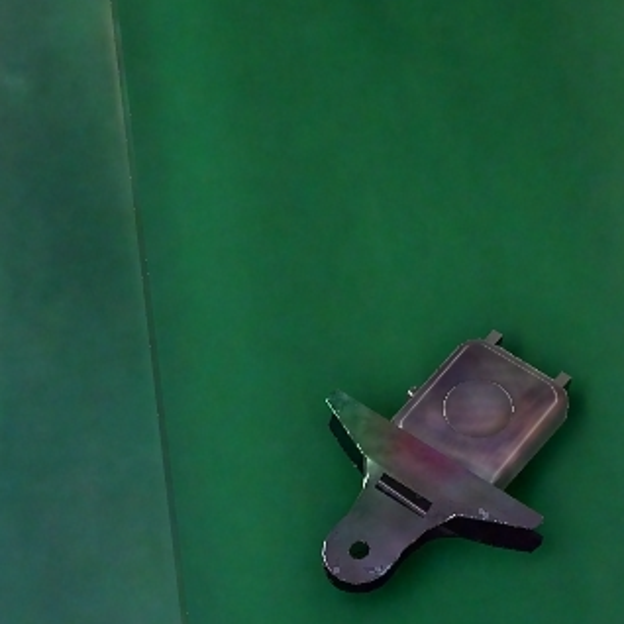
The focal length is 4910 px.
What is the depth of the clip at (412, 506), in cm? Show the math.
Physical size ≈ 4.6 cm
Endpoints: (359, 592), (444, 455)
Size in pixels = √((444 − 359)² + (592 − 455)²) = 161 px
Depth = focal length × physical size / size in pixels = 4910 × 4.6 / 161 = 140.3 cm
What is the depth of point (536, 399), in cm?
138.6
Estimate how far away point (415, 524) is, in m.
1.362
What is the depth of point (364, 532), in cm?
136.1
